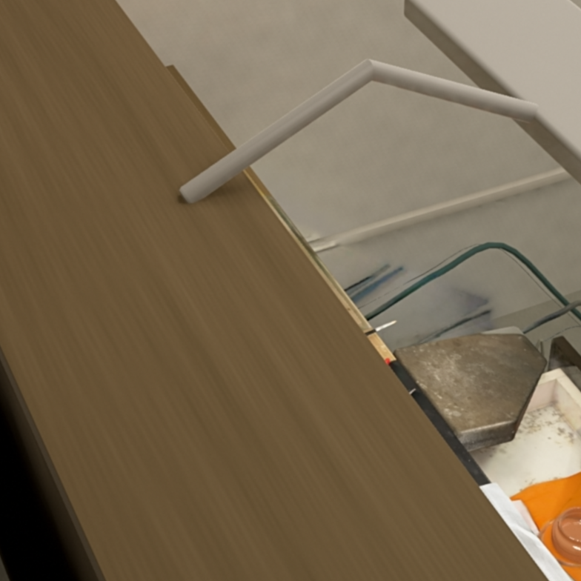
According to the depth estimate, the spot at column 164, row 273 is 44 inches from the camera.
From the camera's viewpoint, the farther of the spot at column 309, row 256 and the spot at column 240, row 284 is the spot at column 309, row 256.
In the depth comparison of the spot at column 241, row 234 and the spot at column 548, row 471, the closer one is the spot at column 241, row 234.
